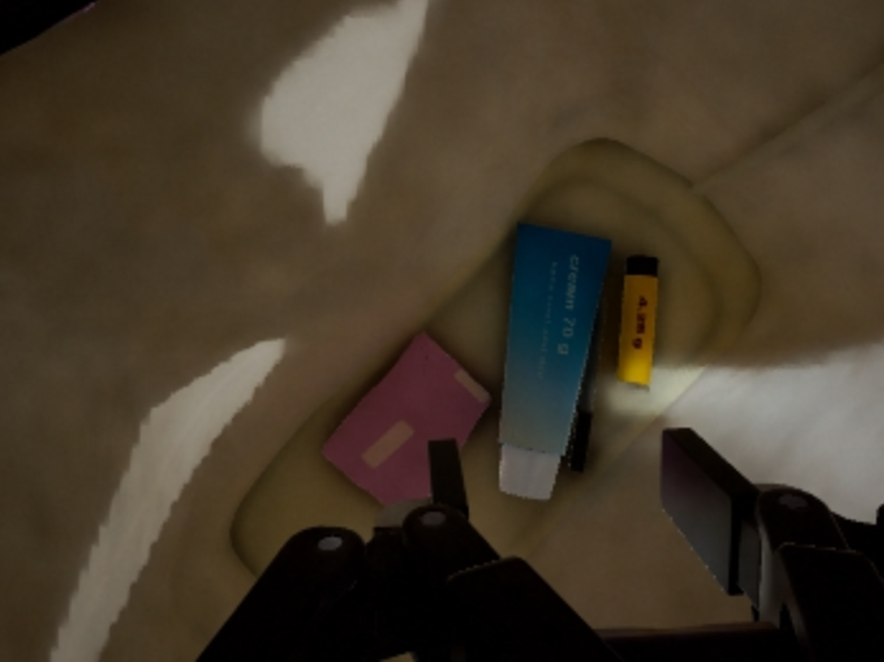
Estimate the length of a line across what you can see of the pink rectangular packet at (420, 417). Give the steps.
Physical span ~ 7.8 cm
Endpoints: (362, 486), (462, 369)
Span in the image = sqrt((462 - 362)**2 + (486 - 369)**2) = 154 px
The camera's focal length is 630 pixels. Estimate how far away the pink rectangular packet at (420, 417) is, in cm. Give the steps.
Depth = focal length * physical span / span in the image = 630 * 7.8 / 154 = 31.9 cm
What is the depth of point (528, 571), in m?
0.09
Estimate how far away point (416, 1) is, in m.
0.16
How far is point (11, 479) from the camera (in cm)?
12.9
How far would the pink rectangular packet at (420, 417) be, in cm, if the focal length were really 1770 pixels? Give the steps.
Depth = focal length * physical span / span in the image = 1770 * 7.8 / 154 = 89.6 cm
